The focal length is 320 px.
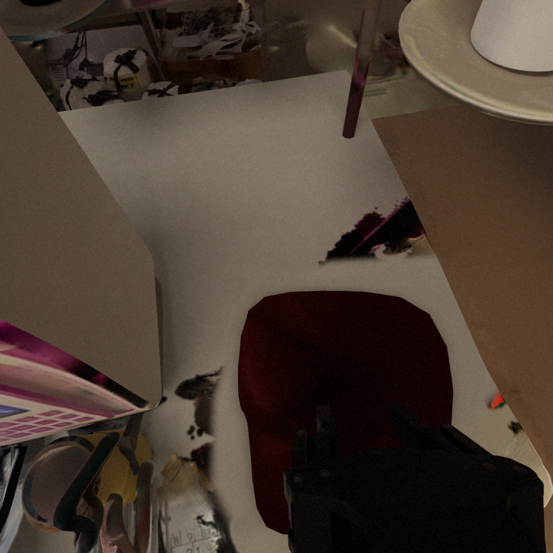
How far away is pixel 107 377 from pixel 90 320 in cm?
2.9

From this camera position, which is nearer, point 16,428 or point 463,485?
point 463,485

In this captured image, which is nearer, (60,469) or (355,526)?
(355,526)

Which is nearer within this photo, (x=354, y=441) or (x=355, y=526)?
(x=355, y=526)

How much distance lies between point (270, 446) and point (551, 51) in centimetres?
28.6

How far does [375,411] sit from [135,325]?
188 millimetres

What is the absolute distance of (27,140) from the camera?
117 mm

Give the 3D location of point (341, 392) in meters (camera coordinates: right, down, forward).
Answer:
(0.051, 0.091, 0.249)

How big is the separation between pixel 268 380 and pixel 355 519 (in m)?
0.167

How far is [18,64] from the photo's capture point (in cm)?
12.1

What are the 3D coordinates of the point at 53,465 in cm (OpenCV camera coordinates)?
(-14.5, 12.4, 20.6)

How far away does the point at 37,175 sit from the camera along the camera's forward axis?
0.388 feet

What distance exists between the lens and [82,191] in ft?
0.509

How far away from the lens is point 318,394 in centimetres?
24.8

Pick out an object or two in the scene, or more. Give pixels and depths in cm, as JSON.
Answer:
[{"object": "scissors", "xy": [104, 525], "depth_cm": 17.5}]

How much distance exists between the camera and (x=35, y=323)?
0.329ft

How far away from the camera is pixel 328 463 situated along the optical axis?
4.77 inches

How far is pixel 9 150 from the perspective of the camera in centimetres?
10.5
